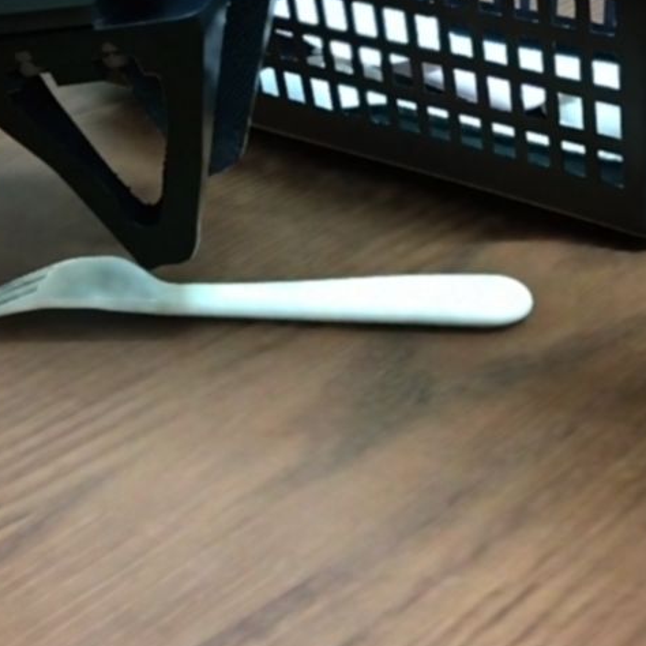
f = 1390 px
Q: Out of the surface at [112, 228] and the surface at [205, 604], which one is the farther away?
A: The surface at [112, 228].
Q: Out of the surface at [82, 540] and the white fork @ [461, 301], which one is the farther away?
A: The white fork @ [461, 301].
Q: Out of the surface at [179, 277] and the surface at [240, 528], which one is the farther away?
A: The surface at [179, 277].
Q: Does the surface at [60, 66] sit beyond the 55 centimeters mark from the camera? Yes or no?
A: No.
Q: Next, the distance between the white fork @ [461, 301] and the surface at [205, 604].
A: 11.7 centimeters.
